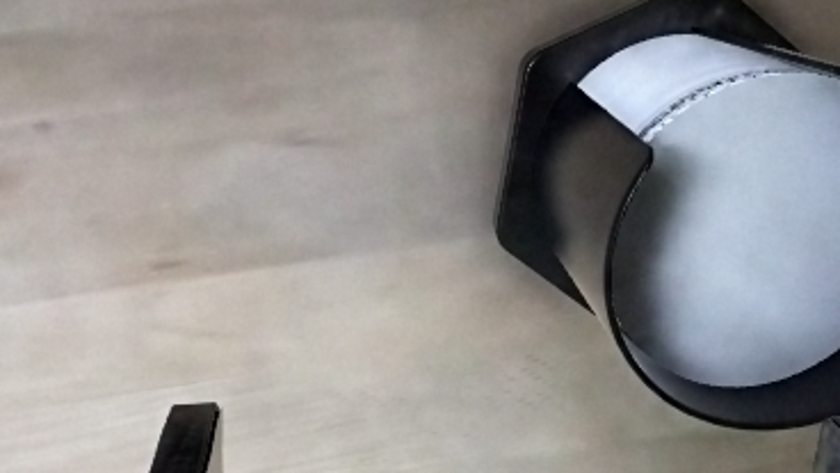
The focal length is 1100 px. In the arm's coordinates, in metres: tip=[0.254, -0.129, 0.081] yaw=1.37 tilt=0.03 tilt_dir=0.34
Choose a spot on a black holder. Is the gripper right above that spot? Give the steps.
Black holder: pixel (574, 197)
Going straight down, the gripper lands at: (421, 218)
Error right in the image ≈ 0.024 m
Error up in the image ≈ 0.020 m
Image right, in the arm's axes = (cos(yaw), sin(yaw)) = (cos(1.37), sin(1.37)) = (0.199, 0.980)
Image up, in the arm's axes = (-sin(yaw), cos(yaw)) = (-0.980, 0.199)
Move = error right × image right + error up × image up = 0.024 × (0.199, 0.980) + 0.020 × (-0.980, 0.199) = (-0.015, 0.028) m
Target = tip + move = (0.254, -0.129) + (-0.015, 0.028) = (0.239, -0.101) m
Length of the move = √((-0.015)² + 0.028²) = 0.032 m
Lined up (within 0.02 m)? 0.032 ≥ 0.02, so no
